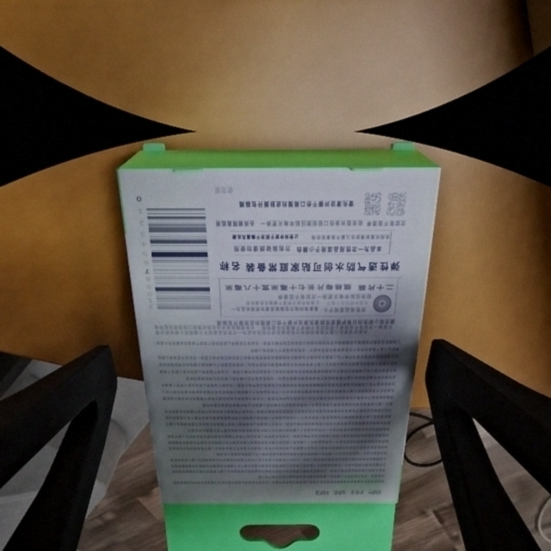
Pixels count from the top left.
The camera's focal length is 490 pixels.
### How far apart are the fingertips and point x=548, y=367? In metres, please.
roughly 0.089 m

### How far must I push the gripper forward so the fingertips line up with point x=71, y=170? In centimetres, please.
Around 2.3 cm to go.

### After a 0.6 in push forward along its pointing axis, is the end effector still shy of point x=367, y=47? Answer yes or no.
Yes

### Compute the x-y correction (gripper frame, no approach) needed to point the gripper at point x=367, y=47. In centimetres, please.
It's 2.3 cm right and 7.4 cm up in the gripper's frame.

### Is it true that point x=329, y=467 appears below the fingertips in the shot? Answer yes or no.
Yes.

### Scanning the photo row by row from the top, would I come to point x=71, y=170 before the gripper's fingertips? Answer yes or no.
Yes.

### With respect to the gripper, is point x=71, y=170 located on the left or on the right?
My answer: left.

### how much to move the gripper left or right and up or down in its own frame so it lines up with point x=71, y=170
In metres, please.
It's 0.052 m left and 0.045 m up.

